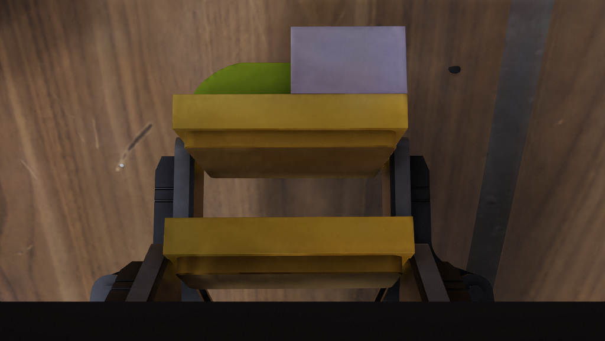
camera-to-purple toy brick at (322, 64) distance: 19.0 cm
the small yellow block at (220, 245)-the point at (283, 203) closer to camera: the small yellow block at (220, 245)
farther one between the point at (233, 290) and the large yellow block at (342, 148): the point at (233, 290)
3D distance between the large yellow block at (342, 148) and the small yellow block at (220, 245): 4.4 cm
